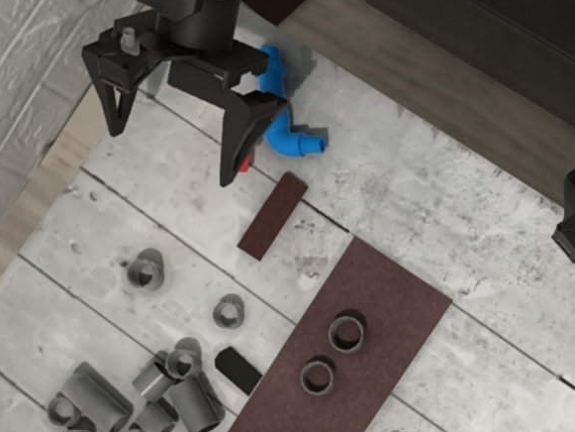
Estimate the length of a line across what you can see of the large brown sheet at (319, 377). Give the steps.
Real span ~ 9.8 cm
Endpoints: (279, 351), (375, 415)
Apparent span = sqrt((375 - 279)**2 + (415 - 351)**2) = 115 px
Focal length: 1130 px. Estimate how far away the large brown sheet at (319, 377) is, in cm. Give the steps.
Distance from the camera = focal length * real span / apparent span = 1130 * 9.8 / 115 = 96.3 cm
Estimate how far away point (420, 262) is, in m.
0.940
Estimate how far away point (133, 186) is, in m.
0.985
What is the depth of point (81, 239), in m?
0.987
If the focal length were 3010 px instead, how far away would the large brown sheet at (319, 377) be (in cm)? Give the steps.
Distance from the camera = focal length * real span / apparent span = 3010 * 9.8 / 115 = 256.5 cm
